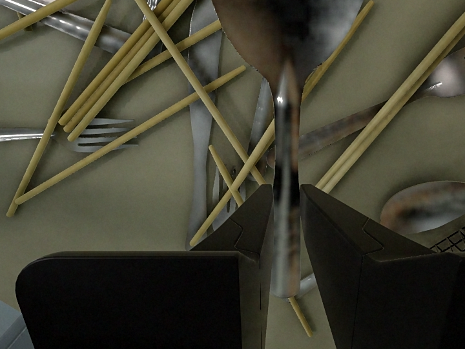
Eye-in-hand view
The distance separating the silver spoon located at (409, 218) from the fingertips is 14.8 cm.
